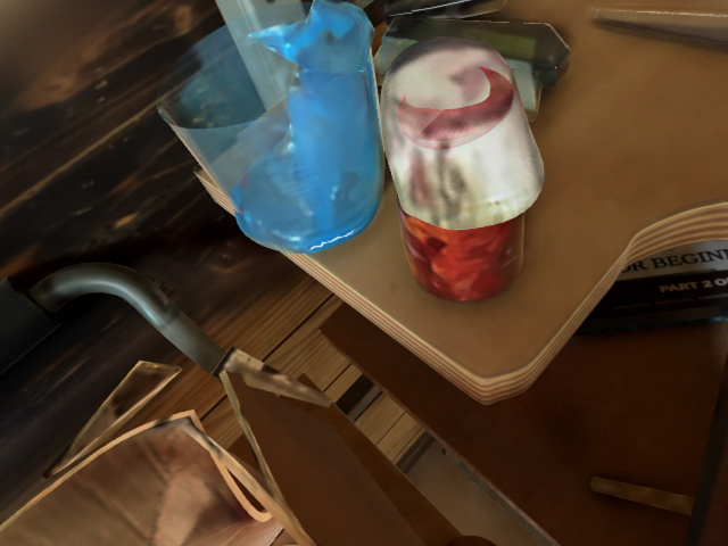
Distance of the spot at pixel x=151, y=428 from the lens in centimeters? Roughly is fine. Digits only.
18
Compute the depth of the spot at pixel x=233, y=405 in camera coordinates. Use centimeters. Roughly is fine. Digits only.
17
Now determine: the spot at pixel x=98, y=488 or the spot at pixel x=512, y=176, which is farther from the camera?
spot at pixel x=98, y=488
Farther one, the spot at pixel x=491, y=254 or the spot at pixel x=445, y=138?
spot at pixel x=491, y=254
The spot at pixel x=372, y=166 is how far from the camera in centimeters? Roughly is fine. Digits only.
15
distance from the spot at pixel x=233, y=405 to the spot at pixel x=512, y=176 in centimeters? Roughly is fine. Digits only.
13
What's the as-the-crow-flies distance from the spot at pixel x=491, y=254 to the spot at pixel x=445, y=138 in centimeters? Roughly is fine. Digits only.
4
